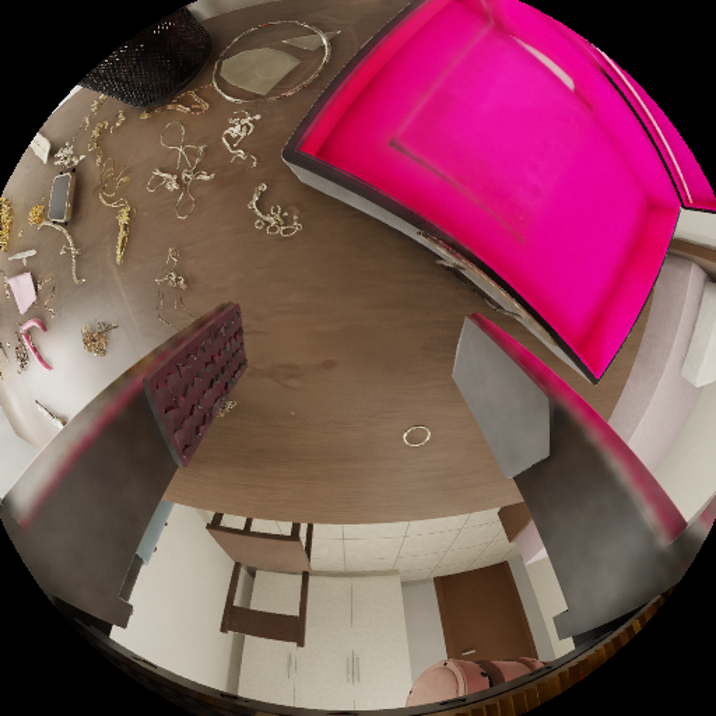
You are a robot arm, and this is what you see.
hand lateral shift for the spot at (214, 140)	89 millimetres to the left
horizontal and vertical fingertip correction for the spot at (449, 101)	53 millimetres to the right, then 118 millimetres up
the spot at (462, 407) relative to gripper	90 millimetres to the right, then 97 millimetres down, then 84 millimetres forward
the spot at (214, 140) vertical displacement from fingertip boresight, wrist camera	107 millimetres up
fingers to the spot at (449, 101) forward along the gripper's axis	66 millimetres
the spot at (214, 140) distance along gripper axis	86 millimetres
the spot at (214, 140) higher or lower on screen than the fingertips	higher
